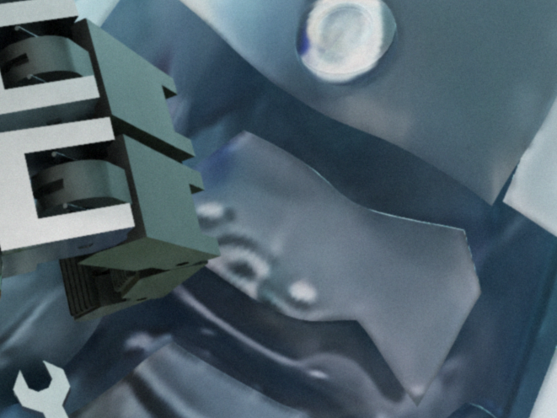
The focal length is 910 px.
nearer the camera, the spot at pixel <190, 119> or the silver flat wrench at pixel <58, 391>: silver flat wrench at pixel <58, 391>
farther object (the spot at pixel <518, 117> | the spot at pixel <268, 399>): spot at pixel <268, 399>
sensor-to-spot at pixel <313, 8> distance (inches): 12
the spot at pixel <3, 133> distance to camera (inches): 7
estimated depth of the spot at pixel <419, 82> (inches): 11
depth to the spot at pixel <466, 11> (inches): 11
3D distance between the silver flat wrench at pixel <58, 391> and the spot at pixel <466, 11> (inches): 8
